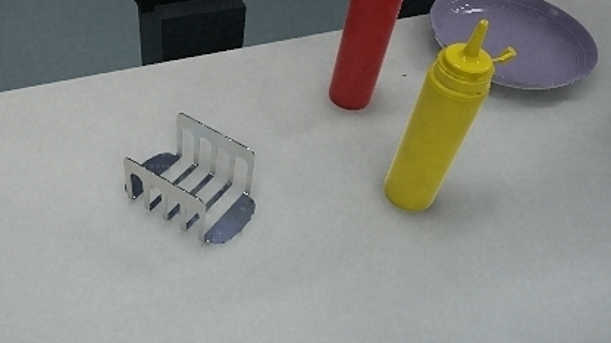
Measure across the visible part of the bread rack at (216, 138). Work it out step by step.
True span: about 8.7 cm
Edge pixels: (167, 221), (220, 133)
Span in pixels = sqrt((220 - 167)^2 + (221 - 133)^2) = 103 px
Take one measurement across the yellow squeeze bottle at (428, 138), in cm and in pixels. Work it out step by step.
True span: about 4.5 cm
Edge pixels: (405, 130), (458, 150)
Span in pixels = sqrt((458 - 405)^2 + (150 - 130)^2) = 57 px
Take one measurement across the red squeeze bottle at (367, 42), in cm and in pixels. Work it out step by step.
True span: about 4.4 cm
Edge pixels: (342, 36), (387, 47)
Span in pixels = sqrt((387 - 342)^2 + (47 - 36)^2) = 46 px
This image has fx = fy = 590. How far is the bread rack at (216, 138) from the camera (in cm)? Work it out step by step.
Depth = focal length * true span / span in pixels = 590 * 8.7 / 103 = 49.8 cm
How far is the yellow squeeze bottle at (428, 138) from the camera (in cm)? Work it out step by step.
Depth = focal length * true span / span in pixels = 590 * 4.5 / 57 = 46.6 cm
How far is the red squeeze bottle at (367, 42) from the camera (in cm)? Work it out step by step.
Depth = focal length * true span / span in pixels = 590 * 4.4 / 46 = 56.4 cm
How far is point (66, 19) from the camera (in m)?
1.850
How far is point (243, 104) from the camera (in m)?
0.604
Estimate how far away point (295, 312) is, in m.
0.457
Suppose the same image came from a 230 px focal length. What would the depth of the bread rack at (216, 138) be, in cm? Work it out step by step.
Depth = focal length * true span / span in pixels = 230 * 8.7 / 103 = 19.4 cm
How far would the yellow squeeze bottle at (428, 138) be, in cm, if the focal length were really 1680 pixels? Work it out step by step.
Depth = focal length * true span / span in pixels = 1680 * 4.5 / 57 = 132.6 cm
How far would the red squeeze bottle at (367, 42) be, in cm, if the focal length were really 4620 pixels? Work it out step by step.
Depth = focal length * true span / span in pixels = 4620 * 4.4 / 46 = 441.9 cm
